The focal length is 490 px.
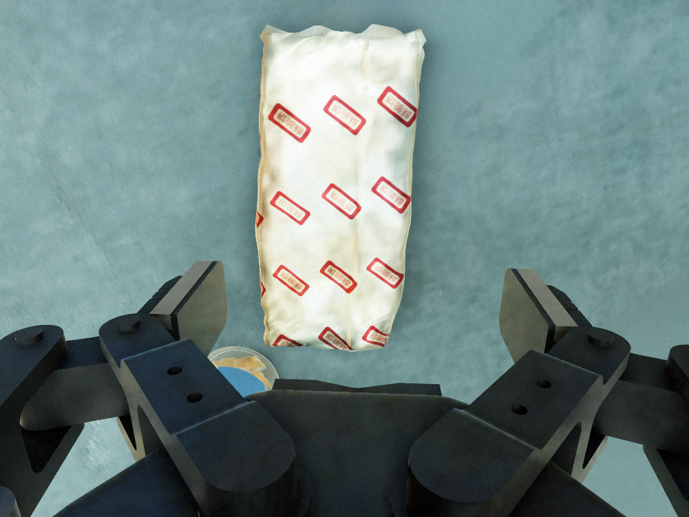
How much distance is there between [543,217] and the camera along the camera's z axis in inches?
10.22

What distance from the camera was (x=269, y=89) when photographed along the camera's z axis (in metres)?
0.209

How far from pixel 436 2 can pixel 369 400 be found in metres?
0.203

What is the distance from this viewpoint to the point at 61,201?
0.269 metres

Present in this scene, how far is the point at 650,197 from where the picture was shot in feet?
0.830

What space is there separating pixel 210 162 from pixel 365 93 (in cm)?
9.5

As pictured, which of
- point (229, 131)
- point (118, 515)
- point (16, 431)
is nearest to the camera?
point (118, 515)

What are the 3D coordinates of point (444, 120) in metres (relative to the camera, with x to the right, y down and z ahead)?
(0.050, -0.069, 0.244)

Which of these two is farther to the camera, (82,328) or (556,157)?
(82,328)

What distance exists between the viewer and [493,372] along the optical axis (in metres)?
0.296

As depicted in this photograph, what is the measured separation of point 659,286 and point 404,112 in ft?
0.586

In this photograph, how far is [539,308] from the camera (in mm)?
118

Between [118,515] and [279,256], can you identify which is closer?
[118,515]

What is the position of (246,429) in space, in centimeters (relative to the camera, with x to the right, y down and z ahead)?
(-1.3, 2.3, 6.6)

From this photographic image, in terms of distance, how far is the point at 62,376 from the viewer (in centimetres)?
10.1

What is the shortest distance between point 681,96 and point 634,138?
2.7 centimetres

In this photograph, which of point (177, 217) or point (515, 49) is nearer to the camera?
point (515, 49)

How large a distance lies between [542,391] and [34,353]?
0.095 meters

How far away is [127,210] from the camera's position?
0.882ft

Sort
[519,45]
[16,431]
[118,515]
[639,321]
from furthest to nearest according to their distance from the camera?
[639,321] > [519,45] > [16,431] > [118,515]

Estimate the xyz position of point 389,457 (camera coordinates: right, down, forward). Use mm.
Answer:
(7, 30, 73)

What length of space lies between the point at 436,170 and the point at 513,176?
0.040m

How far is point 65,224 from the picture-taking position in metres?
0.274
